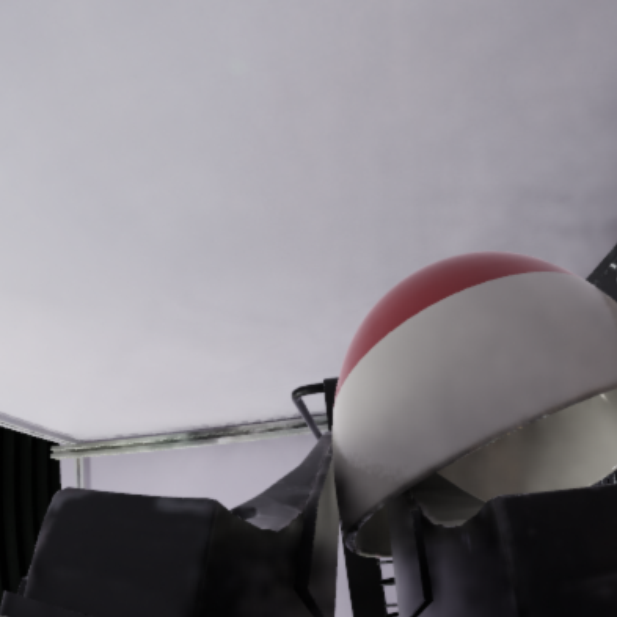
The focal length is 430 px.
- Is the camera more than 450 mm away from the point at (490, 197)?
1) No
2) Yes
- 1
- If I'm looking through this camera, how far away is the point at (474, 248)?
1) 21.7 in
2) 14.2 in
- 2
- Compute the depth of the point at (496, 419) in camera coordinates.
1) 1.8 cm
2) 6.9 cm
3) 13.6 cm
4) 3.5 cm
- 2
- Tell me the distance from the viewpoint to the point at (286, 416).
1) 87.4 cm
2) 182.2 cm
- 1
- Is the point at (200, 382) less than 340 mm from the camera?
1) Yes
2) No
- 2
